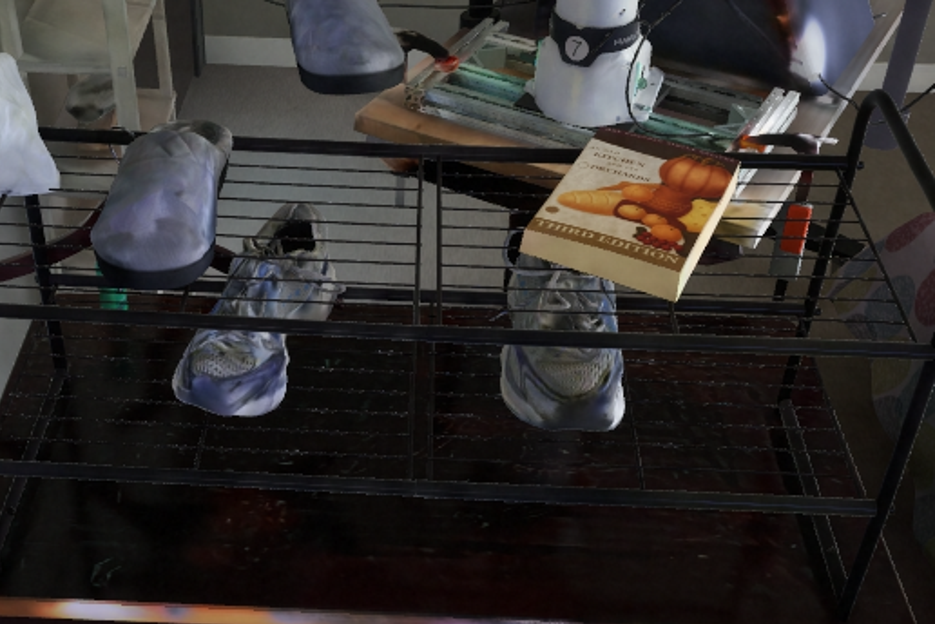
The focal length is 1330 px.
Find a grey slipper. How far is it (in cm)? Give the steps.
Position in the image: (343, 46)
Edge pixels: (293, 48), (401, 48)
Span in the image = 401 - 293 = 108 px
True span ≈ 10.0 cm
Distance = focal length · true span / span in the image = 1330 · 10.0 / 108 = 123.1 cm
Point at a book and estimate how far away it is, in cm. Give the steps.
Position in the image: (645, 214)
Edge pixels: (558, 183), (712, 232)
Span in the image = √((712 - 558)² + (232 - 183)²) = 162 px
True span ≈ 13.8 cm
Distance = focal length · true span / span in the image = 1330 · 13.8 / 162 = 113.3 cm
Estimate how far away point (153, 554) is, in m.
1.27
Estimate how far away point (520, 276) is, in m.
1.28
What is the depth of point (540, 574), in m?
1.26
